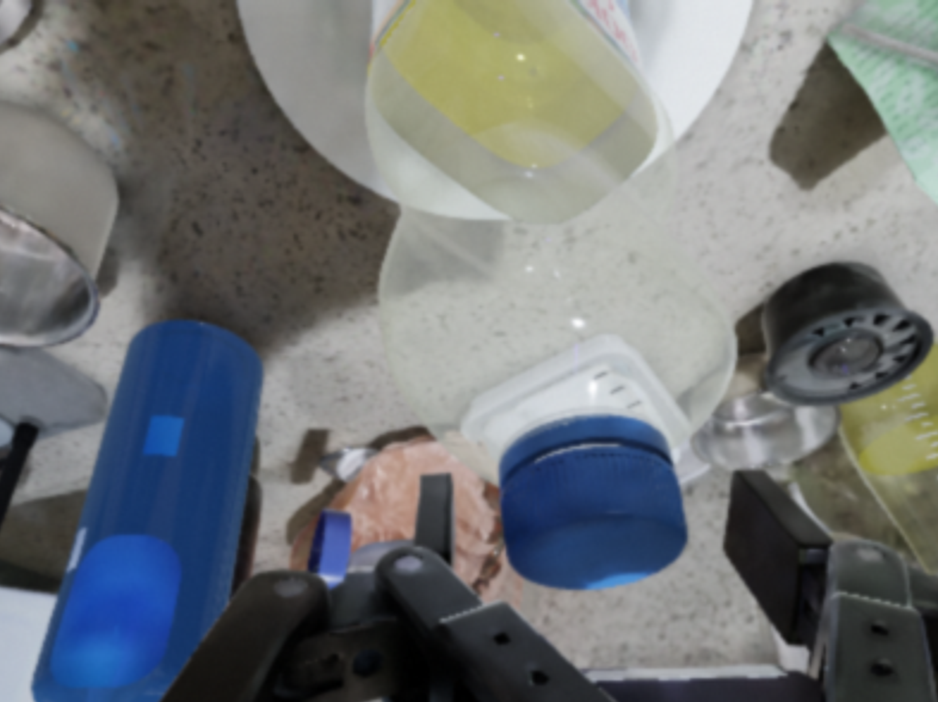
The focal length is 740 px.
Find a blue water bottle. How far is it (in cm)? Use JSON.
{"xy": [151, 521], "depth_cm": 41.3}
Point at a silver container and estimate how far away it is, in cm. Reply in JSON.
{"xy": [1, 218], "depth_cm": 42.7}
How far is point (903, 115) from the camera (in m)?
0.310
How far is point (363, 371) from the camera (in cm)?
55.6
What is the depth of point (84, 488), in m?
0.681
